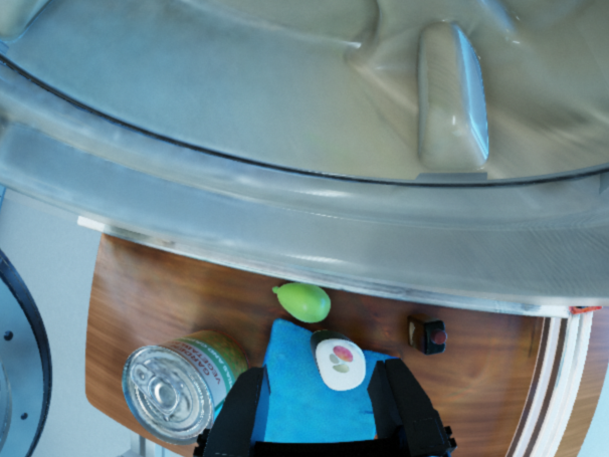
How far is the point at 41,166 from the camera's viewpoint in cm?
8.4

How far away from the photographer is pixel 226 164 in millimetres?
122

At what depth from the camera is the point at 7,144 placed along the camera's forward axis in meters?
0.07

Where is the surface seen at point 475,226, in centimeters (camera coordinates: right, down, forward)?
(7.3, -0.1, 10.3)

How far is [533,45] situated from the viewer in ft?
0.25

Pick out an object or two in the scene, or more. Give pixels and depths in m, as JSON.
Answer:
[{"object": "small black bottle", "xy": [417, 333], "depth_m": 0.174}, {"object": "toy sushi roll", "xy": [344, 355], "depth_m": 0.164}, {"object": "lime-green toy", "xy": [298, 304], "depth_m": 0.181}]

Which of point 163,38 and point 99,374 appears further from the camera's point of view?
point 99,374

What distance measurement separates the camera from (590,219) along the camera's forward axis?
0.202ft

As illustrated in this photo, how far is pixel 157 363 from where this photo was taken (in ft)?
0.45

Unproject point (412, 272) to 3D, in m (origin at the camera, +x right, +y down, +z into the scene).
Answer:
(0.049, 0.020, 0.118)

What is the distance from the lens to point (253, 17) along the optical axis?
4.92 inches

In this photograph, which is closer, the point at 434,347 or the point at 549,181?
the point at 549,181

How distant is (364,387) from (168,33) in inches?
10.43

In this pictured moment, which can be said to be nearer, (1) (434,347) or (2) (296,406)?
(1) (434,347)

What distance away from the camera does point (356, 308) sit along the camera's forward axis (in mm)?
208

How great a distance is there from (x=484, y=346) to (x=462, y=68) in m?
0.22

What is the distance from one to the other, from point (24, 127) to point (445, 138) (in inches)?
7.01

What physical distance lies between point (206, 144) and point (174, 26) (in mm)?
72
